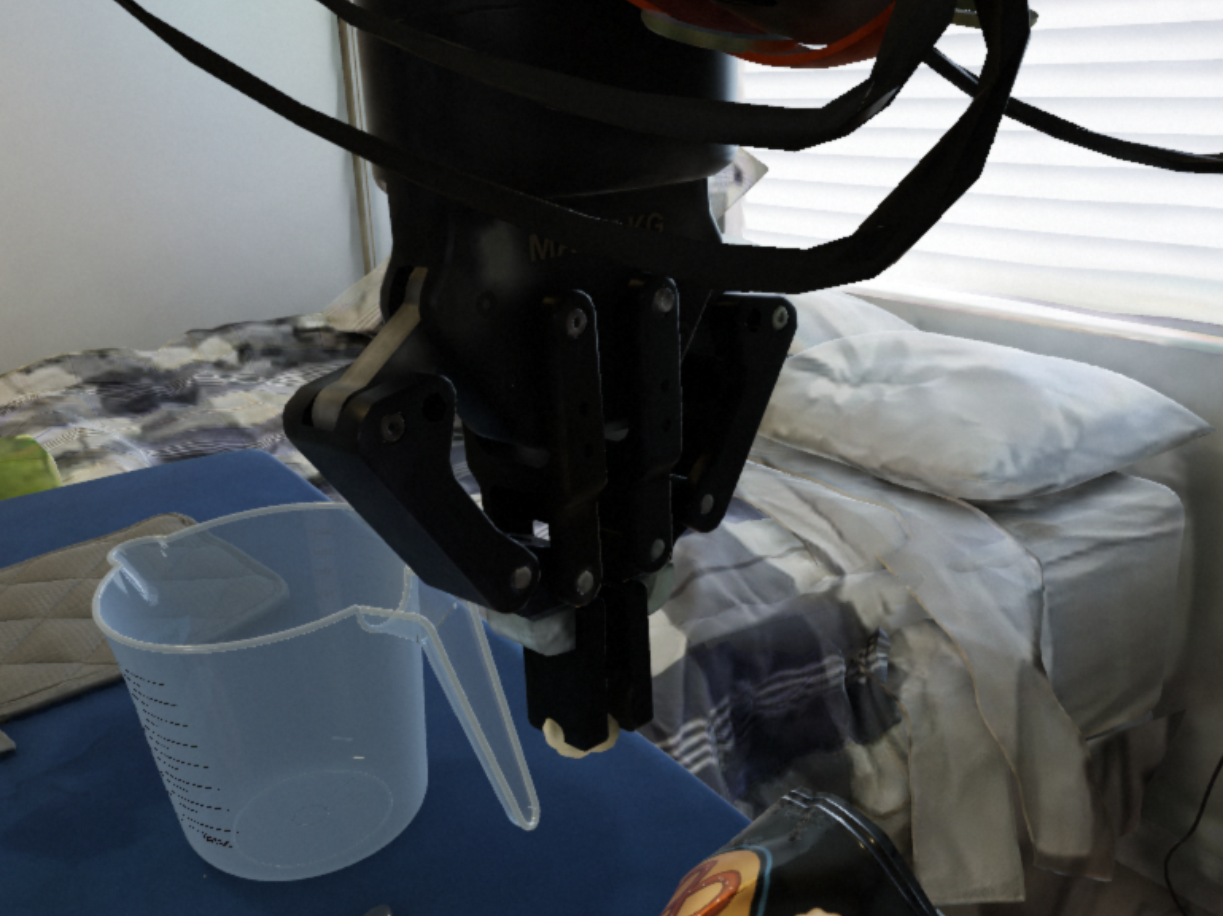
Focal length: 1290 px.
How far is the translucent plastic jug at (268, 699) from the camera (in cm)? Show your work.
True size ≈ 13.4 cm
Edge pixels: (144, 731), (488, 645)
Apparent size = √((488 - 144)² + (731 - 645)²) = 355 px
Depth = focal length · true size / apparent size = 1290 · 13.4 / 355 = 48.7 cm
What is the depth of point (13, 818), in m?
0.587
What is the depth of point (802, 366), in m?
1.584
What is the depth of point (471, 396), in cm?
25.9
